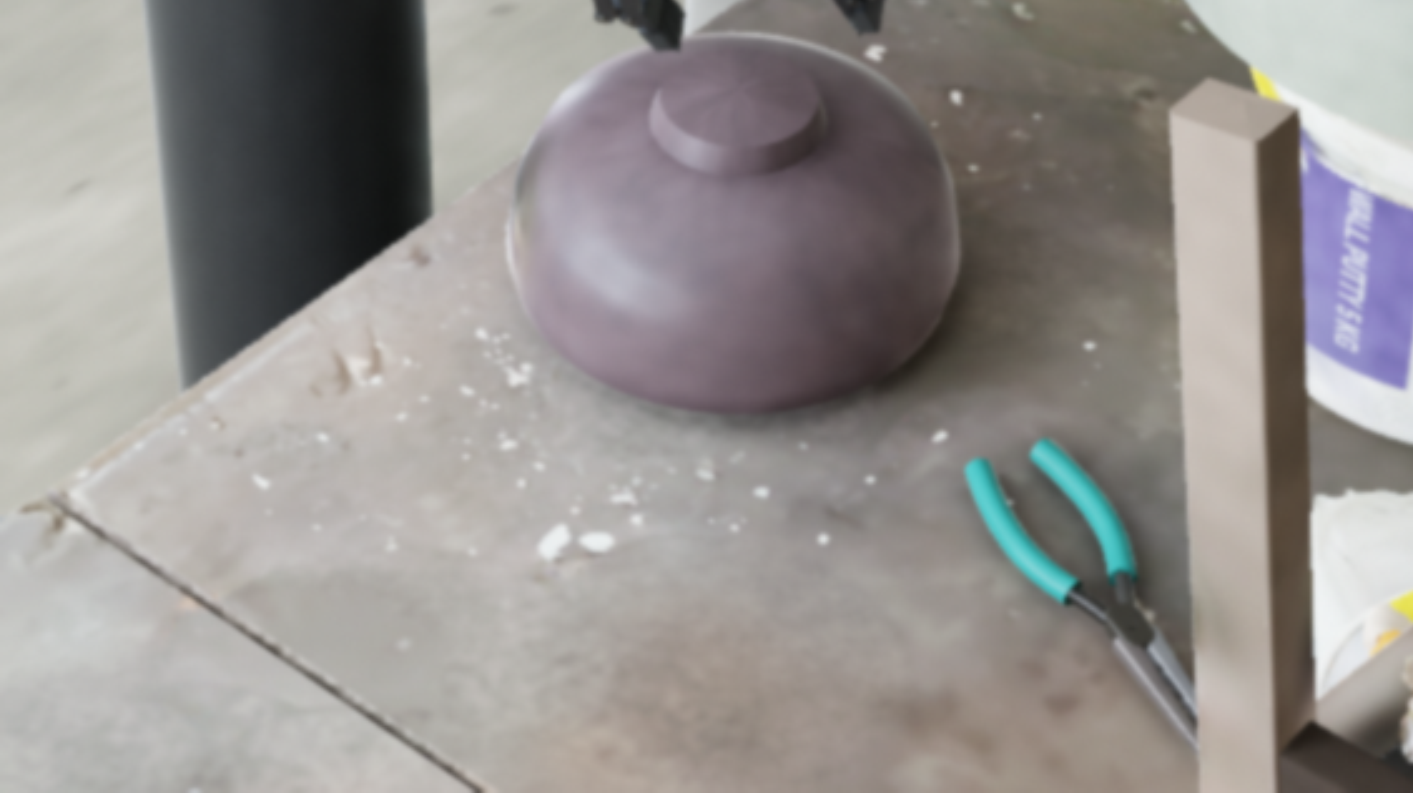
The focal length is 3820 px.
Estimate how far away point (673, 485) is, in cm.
150.4
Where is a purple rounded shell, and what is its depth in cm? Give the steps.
Pixel: (701, 259)
Opposite edges: (510, 223), (956, 223)
Apparent span = 956 - 510 = 446 px
True span ≈ 18.1 cm
Depth = focal length × true span / apparent span = 3820 × 18.1 / 446 = 155.0 cm
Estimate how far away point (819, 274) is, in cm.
150.5
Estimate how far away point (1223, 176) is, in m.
1.036
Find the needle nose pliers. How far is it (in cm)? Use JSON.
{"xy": [1153, 653], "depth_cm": 143.3}
